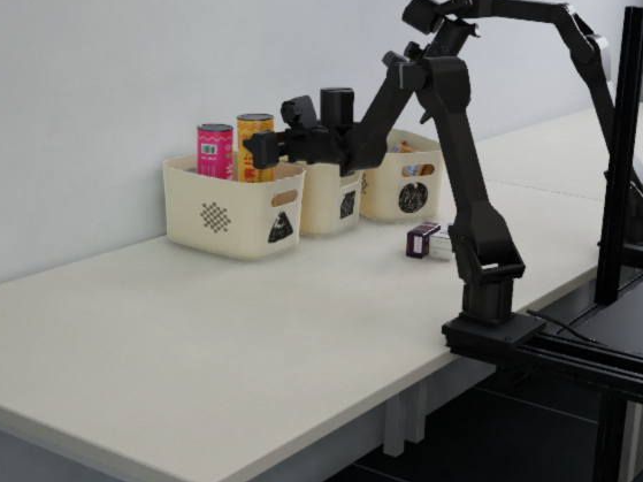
[request] What's farther from the viewpoint: the purple drink carton near (x=413, y=244) or the spot at pixel (x=223, y=449)? Reply in plain English.
[reply] I think the purple drink carton near (x=413, y=244).
[request] When you look at this picture and think about how far things are from the camera, which would you say is nearer, the spot at pixel (x=189, y=384) or the cream bin near (x=197, y=206)? Reply in plain English.
[reply] The spot at pixel (x=189, y=384), it seems.
[request] So which is further, the spot at pixel (x=2, y=224) or the spot at pixel (x=573, y=228)? Reply in plain English.
[reply] The spot at pixel (x=573, y=228), I'd say.
[request] Find the real distance, not the image one, between the purple drink carton near (x=413, y=244) and the cream bin near (x=197, y=206). Reply in plain English.
[reply] My estimate is 40 centimeters.
[request] Looking at this photo, what's the depth of the spot at pixel (x=519, y=316)? Reply in plain English.
[reply] That's 177 centimeters.
[request] Distance of the spot at pixel (x=584, y=398) from the lens? Reply in plain English.
[reply] About 345 centimeters from the camera.
[request] How far from the camera would you say the spot at pixel (x=207, y=370) is? Reply in plain English.
[reply] It's roughly 162 centimeters from the lens.
